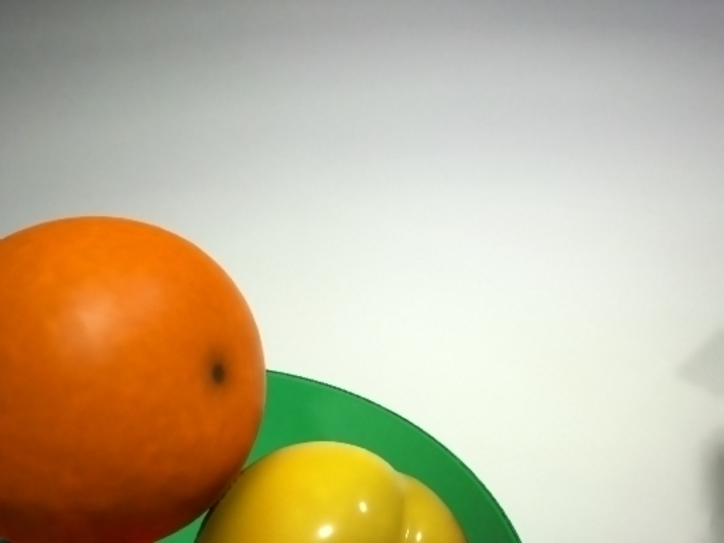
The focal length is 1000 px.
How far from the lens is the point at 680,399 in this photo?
1.227 feet

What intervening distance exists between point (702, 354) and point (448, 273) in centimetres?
11.2

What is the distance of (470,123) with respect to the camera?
58.6 cm

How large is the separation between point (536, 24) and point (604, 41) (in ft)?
0.182

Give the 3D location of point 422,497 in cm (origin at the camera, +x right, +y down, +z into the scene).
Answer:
(1.2, 4.6, 20.2)

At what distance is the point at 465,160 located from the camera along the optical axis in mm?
544

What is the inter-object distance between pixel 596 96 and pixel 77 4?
0.398 meters

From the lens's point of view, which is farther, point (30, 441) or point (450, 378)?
point (450, 378)

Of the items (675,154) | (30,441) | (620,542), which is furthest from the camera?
(675,154)

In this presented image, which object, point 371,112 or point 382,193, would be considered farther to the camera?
point 371,112

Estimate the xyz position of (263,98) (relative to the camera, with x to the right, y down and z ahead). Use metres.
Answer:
(-0.060, -0.106, 0.612)

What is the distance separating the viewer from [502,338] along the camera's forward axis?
404 millimetres

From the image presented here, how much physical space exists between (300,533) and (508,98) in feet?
1.554

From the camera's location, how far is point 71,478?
0.579 ft

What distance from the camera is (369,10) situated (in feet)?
2.502

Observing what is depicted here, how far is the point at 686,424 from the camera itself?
362 millimetres

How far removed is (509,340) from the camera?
404mm

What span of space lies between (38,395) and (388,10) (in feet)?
2.082

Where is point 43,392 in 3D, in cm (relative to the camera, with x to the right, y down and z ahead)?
(-5.5, 2.1, 17.4)

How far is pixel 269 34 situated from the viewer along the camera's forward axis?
711 mm

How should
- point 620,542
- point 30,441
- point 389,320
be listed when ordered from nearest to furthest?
1. point 30,441
2. point 620,542
3. point 389,320

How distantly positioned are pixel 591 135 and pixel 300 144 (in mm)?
168

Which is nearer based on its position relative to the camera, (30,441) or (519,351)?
(30,441)
